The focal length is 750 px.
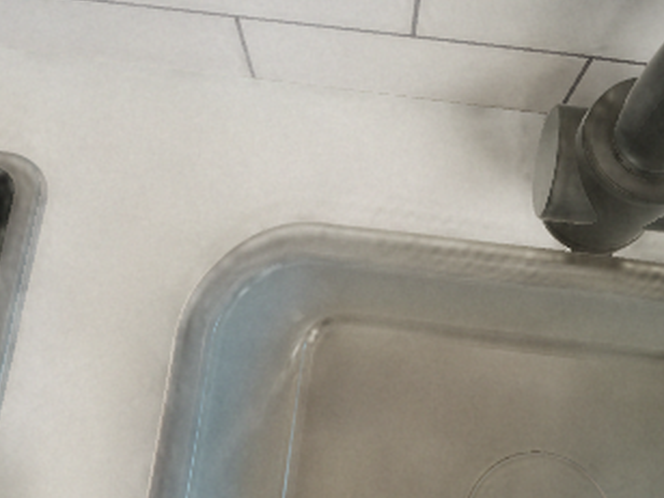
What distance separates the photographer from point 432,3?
0.628 ft

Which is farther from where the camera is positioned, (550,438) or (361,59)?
(550,438)

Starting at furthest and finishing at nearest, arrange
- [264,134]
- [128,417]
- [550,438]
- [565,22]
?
[550,438] > [264,134] > [128,417] > [565,22]

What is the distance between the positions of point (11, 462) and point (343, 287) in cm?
11.4

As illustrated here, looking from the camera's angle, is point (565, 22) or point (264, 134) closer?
point (565, 22)

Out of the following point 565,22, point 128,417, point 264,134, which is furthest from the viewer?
point 264,134

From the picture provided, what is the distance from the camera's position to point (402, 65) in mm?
224

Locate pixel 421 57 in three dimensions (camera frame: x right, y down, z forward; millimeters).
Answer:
(26, -55, 218)

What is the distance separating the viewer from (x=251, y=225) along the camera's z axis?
9.20 inches

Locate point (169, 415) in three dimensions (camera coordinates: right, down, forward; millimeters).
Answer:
(-47, 48, 215)

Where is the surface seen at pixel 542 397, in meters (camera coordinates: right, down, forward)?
(0.080, 0.056, 0.278)

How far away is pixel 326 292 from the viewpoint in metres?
0.258

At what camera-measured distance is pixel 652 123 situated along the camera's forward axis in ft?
0.534

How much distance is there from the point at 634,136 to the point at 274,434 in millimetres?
159

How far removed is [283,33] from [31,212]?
3.72 inches

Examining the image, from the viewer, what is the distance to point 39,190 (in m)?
0.236

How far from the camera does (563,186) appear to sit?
0.193m

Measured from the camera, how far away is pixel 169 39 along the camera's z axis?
0.231 metres

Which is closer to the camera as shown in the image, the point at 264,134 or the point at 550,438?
the point at 264,134

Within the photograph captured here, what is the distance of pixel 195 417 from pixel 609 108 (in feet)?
0.458

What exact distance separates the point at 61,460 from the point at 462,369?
0.475 feet

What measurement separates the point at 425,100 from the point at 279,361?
10.3 cm

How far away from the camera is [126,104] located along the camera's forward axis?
246 mm
